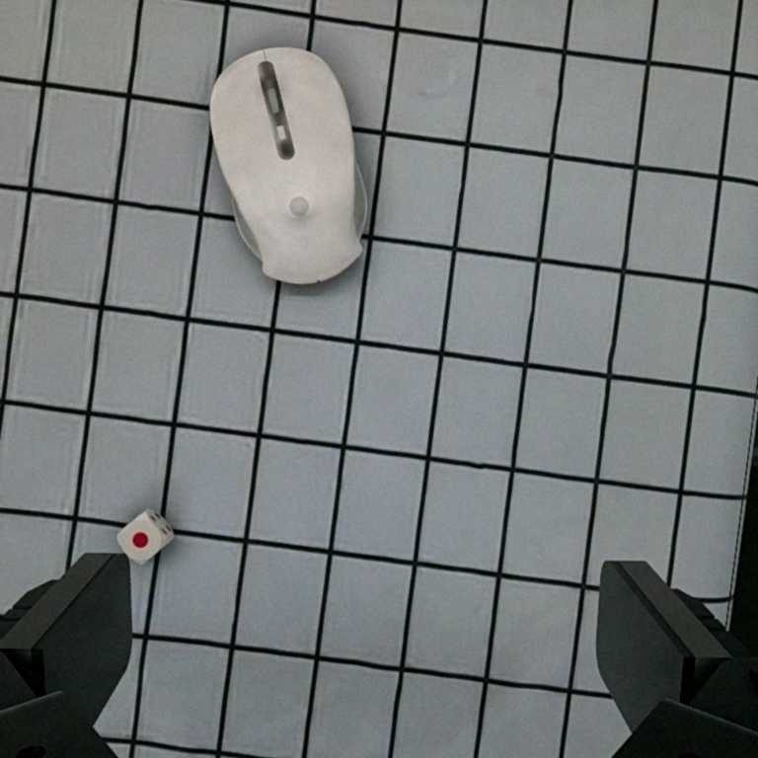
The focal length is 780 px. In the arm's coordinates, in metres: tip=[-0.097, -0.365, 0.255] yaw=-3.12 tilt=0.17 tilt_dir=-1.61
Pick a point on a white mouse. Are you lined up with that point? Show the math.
White mouse: pixel (275, 96)
Spot straight below the gripper: (362, 472)
Gap right in the picture ~ -0.039 m
Gap up in the picture ~ 0.156 m
Picture right, in the arm's axes = (cos(yaw), sin(yaw)) = (cos(-3.12), sin(-3.12)) = (-1.000, -0.022)
Picture up, in the arm's axes = (-sin(yaw), cos(yaw)) = (0.022, -1.000)
Move = gap right * picture right + gap up * picture up = -0.039 * (-1.000, -0.022) + 0.156 * (0.022, -1.000) = (0.042, -0.155) m
Target = tip + move = (-0.097, -0.365) + (0.042, -0.155) = (-0.055, -0.520) m
Length of the move = sqrt(0.042**2 + (-0.155)**2) = 0.161 m
Lined up (within 0.02 m)? 0.161 >= 0.02, so no
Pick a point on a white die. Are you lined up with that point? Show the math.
White die: pixel (134, 534)
Spot straight below the gripper: (362, 472)
Gap right in the picture ~ -0.096 m
Gap up in the picture ~ -0.026 m
Picture right, in the arm's axes = (cos(yaw), sin(yaw)) = (cos(-3.12), sin(-3.12)) = (-1.000, -0.022)
Picture up, in the arm's axes = (-sin(yaw), cos(yaw)) = (0.022, -1.000)
Move = gap right * picture right + gap up * picture up = -0.096 * (-1.000, -0.022) + (-0.026) * (0.022, -1.000) = (0.095, 0.028) m
Target = tip + move = (-0.097, -0.365) + (0.095, 0.028) = (-0.002, -0.337) m
Length of the move = sqrt(0.095**2 + 0.028**2) = 0.099 m
Lined up (within 0.02 m)? 0.099 >= 0.02, so no
